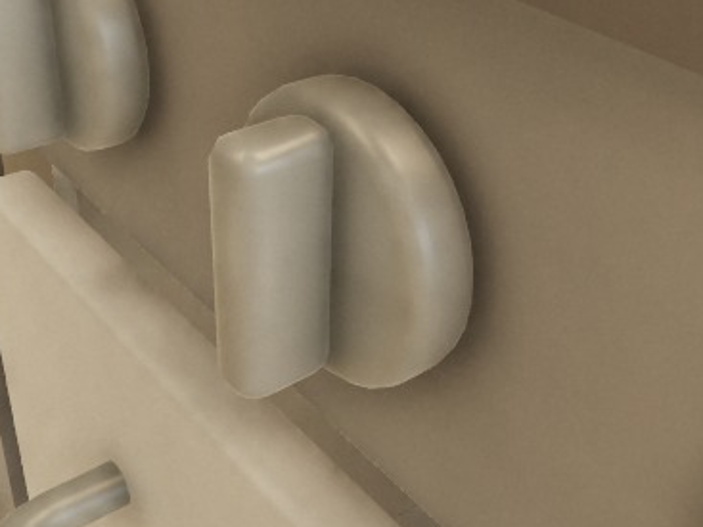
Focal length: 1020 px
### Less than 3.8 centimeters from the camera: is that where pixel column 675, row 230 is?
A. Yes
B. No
B

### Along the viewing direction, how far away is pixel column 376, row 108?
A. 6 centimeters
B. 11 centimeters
B

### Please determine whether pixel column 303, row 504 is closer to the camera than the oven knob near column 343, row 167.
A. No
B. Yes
A

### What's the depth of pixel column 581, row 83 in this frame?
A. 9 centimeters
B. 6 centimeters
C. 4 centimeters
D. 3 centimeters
A

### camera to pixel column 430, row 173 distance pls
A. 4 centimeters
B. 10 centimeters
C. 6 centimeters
B

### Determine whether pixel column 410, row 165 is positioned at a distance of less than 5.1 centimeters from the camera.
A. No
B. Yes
A

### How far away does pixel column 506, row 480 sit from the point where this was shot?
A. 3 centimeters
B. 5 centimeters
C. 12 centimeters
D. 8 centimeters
C

